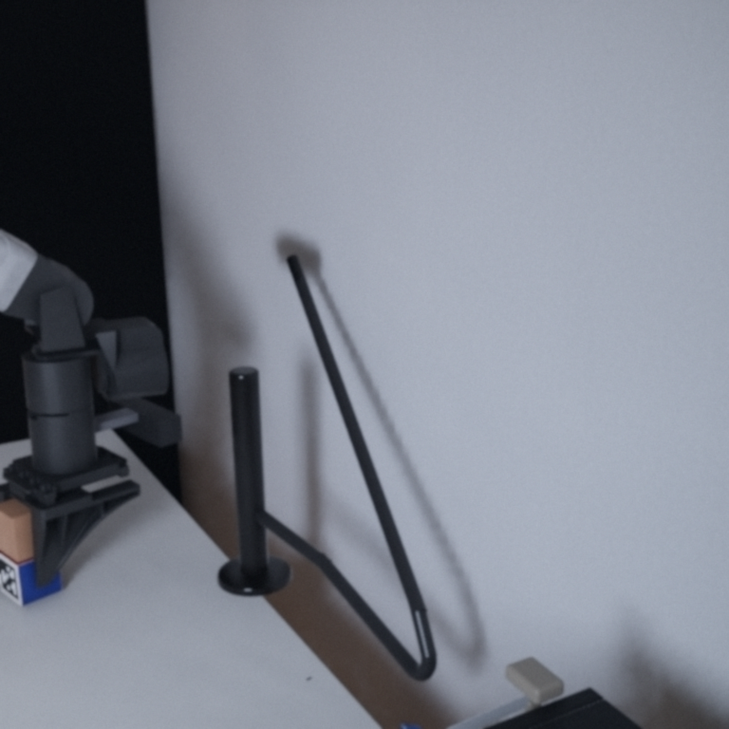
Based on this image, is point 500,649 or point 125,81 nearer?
point 500,649

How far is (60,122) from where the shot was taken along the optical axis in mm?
1301

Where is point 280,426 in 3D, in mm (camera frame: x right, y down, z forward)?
(-93, 69, 1165)

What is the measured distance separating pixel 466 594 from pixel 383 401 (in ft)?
0.61

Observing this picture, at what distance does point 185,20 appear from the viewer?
1.22 meters

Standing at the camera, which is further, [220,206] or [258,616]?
[220,206]

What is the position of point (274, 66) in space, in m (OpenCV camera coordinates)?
(-0.088, -0.291, 1.028)

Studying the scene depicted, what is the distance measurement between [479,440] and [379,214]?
0.22 metres

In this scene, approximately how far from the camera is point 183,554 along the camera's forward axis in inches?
40.44

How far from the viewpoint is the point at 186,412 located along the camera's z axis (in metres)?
1.46

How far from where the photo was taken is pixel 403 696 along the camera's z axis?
100.3 cm

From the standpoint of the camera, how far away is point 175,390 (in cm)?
148.7

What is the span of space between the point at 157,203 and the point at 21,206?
174 mm

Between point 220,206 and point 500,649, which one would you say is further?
point 220,206

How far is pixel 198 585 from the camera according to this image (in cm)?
97.1

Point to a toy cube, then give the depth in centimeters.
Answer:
(21, 589), 93.2 centimeters

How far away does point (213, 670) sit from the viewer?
84.2cm

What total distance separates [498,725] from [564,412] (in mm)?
238
